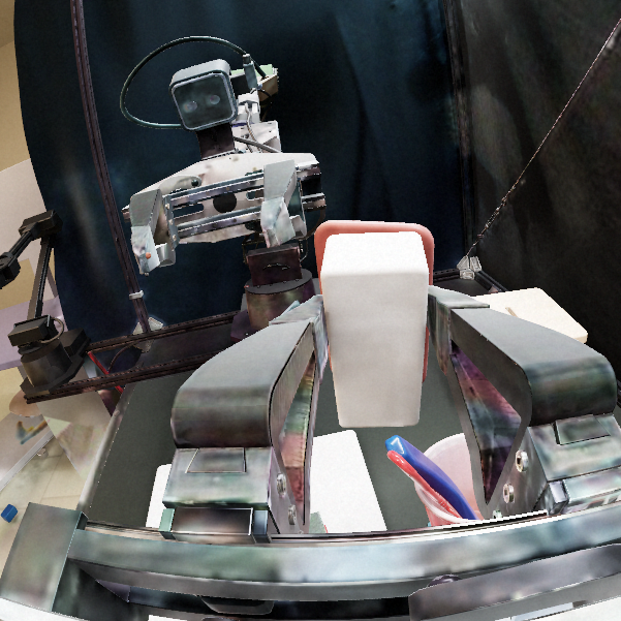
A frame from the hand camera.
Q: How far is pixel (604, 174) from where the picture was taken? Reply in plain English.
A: Looking through the camera, pixel (604, 174) is about 43.5 cm away.
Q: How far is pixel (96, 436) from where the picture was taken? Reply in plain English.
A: Looking through the camera, pixel (96, 436) is about 137.5 cm away.
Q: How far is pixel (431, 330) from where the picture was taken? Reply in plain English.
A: Looking through the camera, pixel (431, 330) is about 13.3 cm away.
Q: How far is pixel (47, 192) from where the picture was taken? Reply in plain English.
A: Looking through the camera, pixel (47, 192) is about 85.6 cm away.
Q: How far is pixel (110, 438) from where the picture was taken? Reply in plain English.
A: Looking through the camera, pixel (110, 438) is about 61.0 cm away.
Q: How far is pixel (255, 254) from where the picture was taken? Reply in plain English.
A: Looking through the camera, pixel (255, 254) is about 72.6 cm away.
